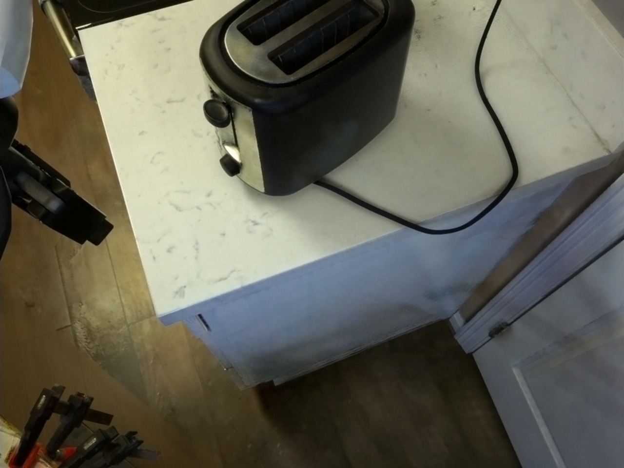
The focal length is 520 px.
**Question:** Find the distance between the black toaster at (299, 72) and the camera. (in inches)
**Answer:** about 21 inches

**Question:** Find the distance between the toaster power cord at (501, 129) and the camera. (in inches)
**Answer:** about 29 inches

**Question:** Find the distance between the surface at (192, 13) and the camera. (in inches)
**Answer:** about 32 inches

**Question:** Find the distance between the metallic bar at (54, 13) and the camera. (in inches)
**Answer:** about 36 inches

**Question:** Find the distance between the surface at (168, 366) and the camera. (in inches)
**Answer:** about 59 inches

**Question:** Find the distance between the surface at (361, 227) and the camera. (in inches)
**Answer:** about 26 inches

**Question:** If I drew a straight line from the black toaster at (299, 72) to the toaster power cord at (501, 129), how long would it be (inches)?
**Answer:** about 13 inches

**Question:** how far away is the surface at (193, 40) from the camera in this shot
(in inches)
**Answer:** about 31 inches

